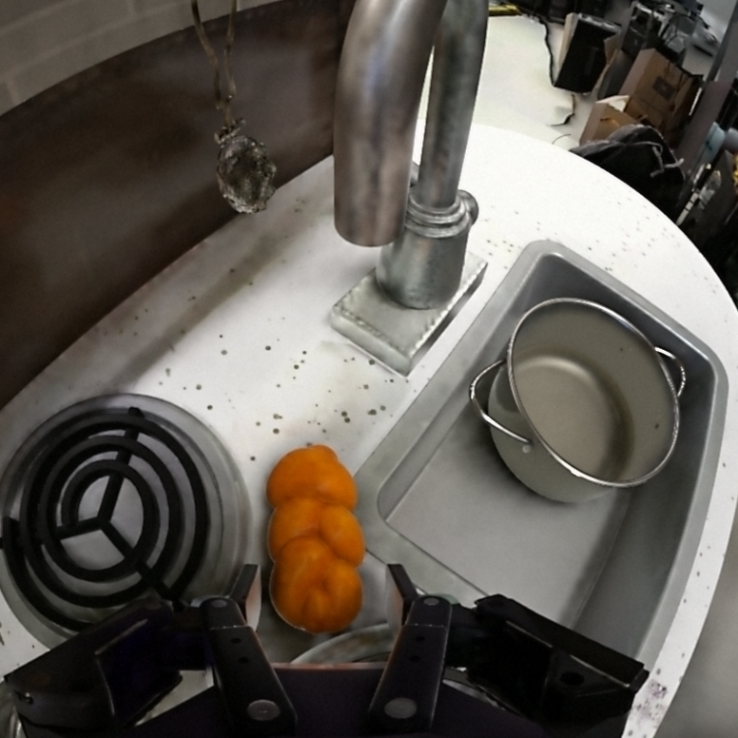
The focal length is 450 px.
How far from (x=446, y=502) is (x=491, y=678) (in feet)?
0.52

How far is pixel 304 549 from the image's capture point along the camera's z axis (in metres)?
0.16

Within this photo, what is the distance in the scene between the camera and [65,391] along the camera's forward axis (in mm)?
205

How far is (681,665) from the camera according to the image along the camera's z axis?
0.528ft

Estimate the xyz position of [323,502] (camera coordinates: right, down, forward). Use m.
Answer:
(-0.018, 0.054, 0.177)

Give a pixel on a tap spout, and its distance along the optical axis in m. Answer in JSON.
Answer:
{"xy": [378, 133], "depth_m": 0.086}

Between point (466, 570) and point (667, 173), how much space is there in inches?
41.37

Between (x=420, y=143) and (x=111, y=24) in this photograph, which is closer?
(x=111, y=24)

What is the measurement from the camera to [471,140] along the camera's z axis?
0.38 meters

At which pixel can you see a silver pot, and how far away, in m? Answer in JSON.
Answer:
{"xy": [562, 404], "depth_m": 0.312}

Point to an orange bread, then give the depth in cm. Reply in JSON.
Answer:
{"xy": [306, 552], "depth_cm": 16.0}

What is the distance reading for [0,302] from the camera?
16.3 cm

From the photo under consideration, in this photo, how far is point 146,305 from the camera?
24.0 centimetres

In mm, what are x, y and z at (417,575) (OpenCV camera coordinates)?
(22, 88, 179)

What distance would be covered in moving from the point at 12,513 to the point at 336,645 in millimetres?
163

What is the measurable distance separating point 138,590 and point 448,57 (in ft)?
0.77

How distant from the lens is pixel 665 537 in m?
0.21

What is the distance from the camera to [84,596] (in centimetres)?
14.0

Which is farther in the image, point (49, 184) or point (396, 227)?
point (49, 184)

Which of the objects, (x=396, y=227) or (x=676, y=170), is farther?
(x=676, y=170)
